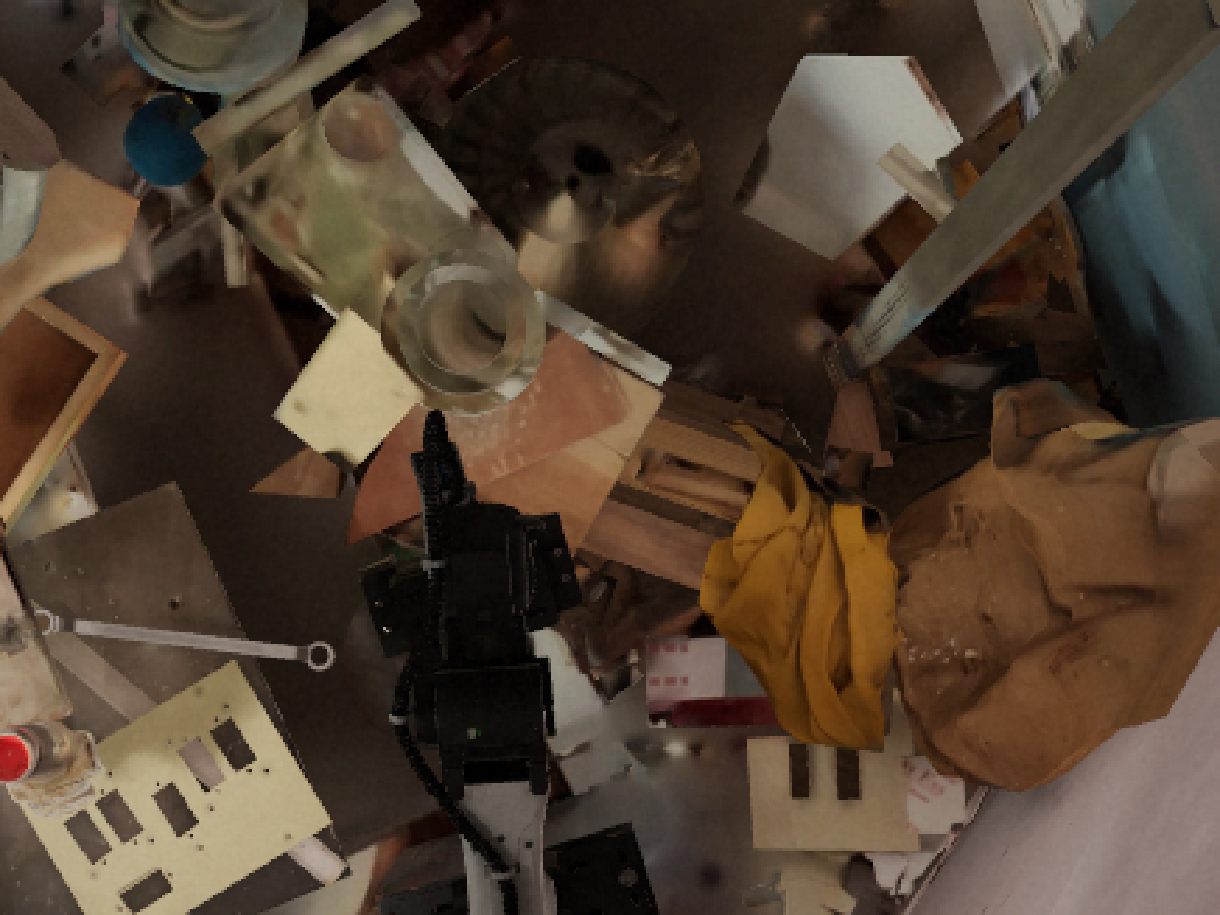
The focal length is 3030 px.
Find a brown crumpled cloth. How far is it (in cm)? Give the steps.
Location: (1056, 628)
Edges: (1052, 381), (1052, 779)
Size in pixels = 779 − 381 = 398 px
Physical size ≈ 33.8 cm
Distance = focal length × physical size / size in pixels = 3030 × 33.8 / 398 = 257.3 cm
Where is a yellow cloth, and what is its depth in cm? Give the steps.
Location: (826, 600)
Edges: (785, 730), (811, 474)
Size in pixels = √((811 − 785)² + (730 − 474)²) = 257 px
Physical size ≈ 23.7 cm
Distance = focal length × physical size / size in pixels = 3030 × 23.7 / 257 = 279.4 cm
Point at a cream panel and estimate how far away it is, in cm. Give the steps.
Location: (272, 804)
Edges: (61, 877), (282, 741)
Size in pixels = √((282 − 61)² + (877 − 741)²) = 259 px
Physical size ≈ 20.5 cm
Distance = focal length × physical size / size in pixels = 3030 × 20.5 / 259 = 239.8 cm
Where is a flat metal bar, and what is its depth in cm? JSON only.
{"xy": [57, 642], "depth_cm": 242.7}
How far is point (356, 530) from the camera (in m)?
2.538
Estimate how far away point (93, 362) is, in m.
2.519
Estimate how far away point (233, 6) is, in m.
2.187
